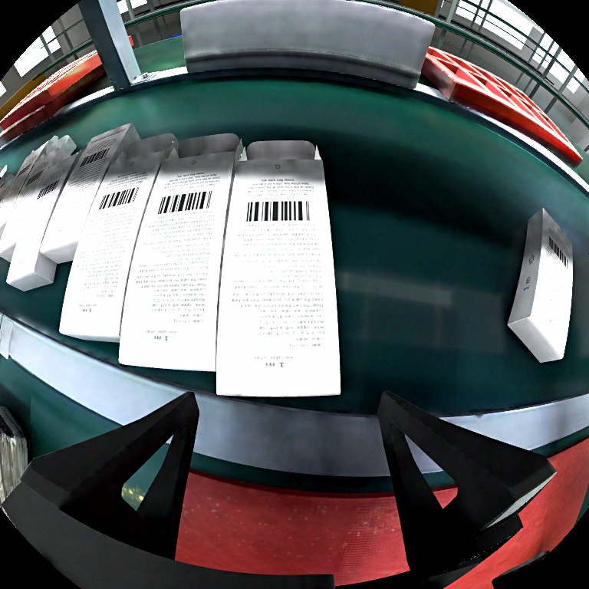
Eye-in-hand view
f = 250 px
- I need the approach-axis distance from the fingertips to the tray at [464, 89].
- 21.4cm.
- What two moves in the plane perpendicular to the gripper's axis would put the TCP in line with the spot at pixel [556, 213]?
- 39.2cm right and 12.2cm up.
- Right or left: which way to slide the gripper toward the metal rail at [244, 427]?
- Left.
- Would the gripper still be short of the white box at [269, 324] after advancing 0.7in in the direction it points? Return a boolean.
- True
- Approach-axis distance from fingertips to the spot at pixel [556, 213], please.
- 14.7cm.
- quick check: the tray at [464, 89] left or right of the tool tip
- Right.
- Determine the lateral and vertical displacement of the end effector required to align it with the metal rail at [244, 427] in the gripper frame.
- 2.6cm left and 3.4cm down.
